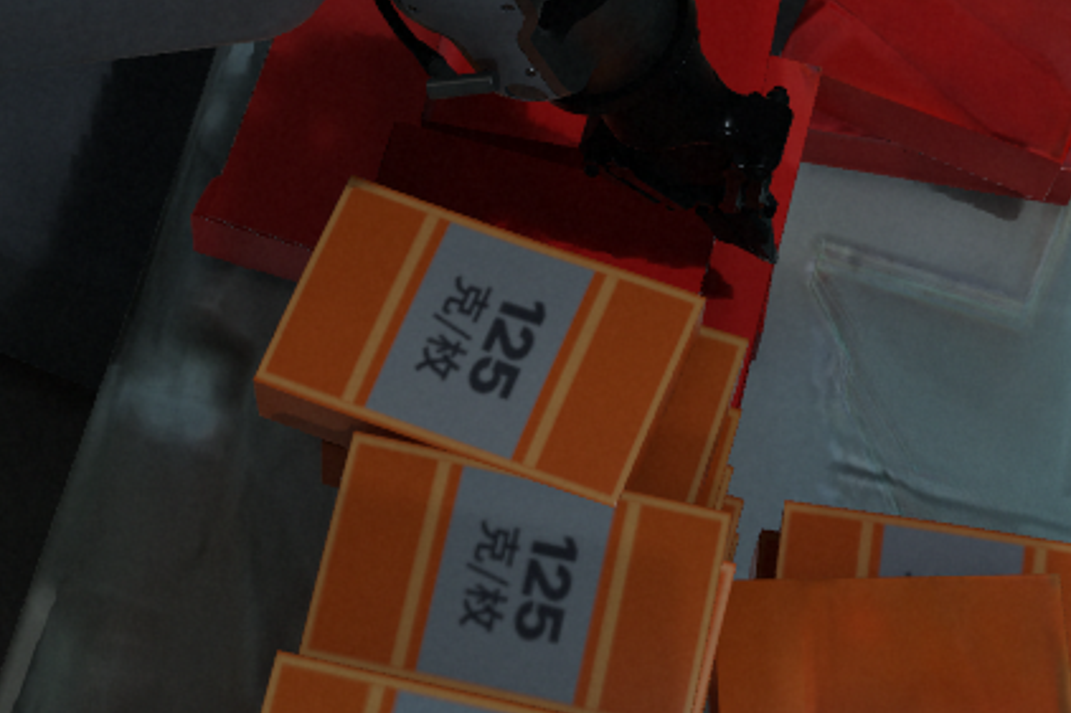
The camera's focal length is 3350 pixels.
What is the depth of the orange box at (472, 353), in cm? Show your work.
True size ≈ 15.7 cm
Edge pixels: (293, 291), (661, 419)
Apparent size = √((661 − 293)² + (419 − 291)²) = 390 px
Depth = focal length × true size / apparent size = 3350 × 15.7 / 390 = 134.9 cm
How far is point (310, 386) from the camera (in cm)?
133.5
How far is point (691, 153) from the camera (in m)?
1.396
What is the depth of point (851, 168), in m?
1.778
